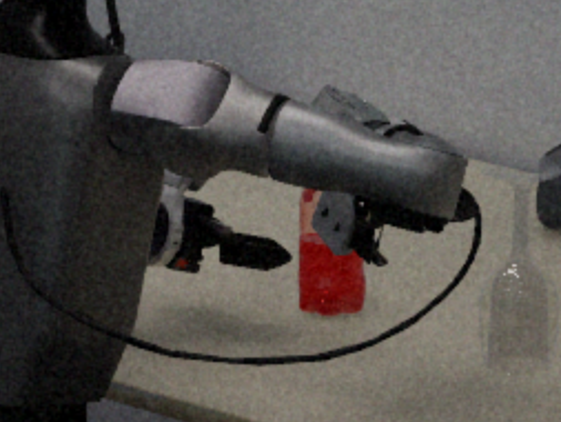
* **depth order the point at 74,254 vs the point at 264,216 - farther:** point at 264,216
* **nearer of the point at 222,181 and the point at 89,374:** point at 89,374
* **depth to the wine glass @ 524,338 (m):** 4.33
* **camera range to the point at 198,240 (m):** 4.42
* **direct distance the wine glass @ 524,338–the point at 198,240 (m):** 0.31
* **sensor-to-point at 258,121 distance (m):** 3.96
